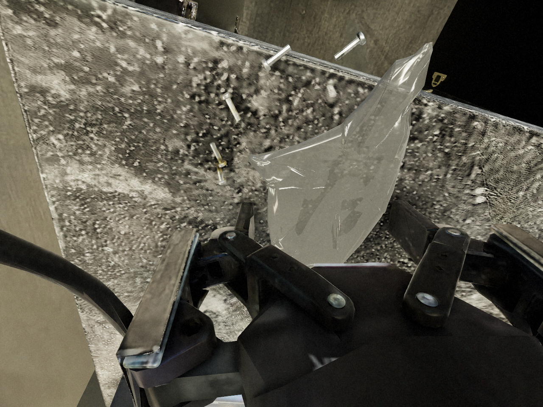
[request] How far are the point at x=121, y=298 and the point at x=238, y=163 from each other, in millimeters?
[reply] ~161 mm.
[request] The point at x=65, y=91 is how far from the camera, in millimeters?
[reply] ~119 mm.
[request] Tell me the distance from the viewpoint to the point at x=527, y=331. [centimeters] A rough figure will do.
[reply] ~9 cm.
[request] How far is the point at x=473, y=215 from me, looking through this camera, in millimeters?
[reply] ~168 mm.
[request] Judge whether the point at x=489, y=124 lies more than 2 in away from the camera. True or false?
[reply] True.
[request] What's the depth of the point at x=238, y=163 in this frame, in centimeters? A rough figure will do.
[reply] ~14 cm.
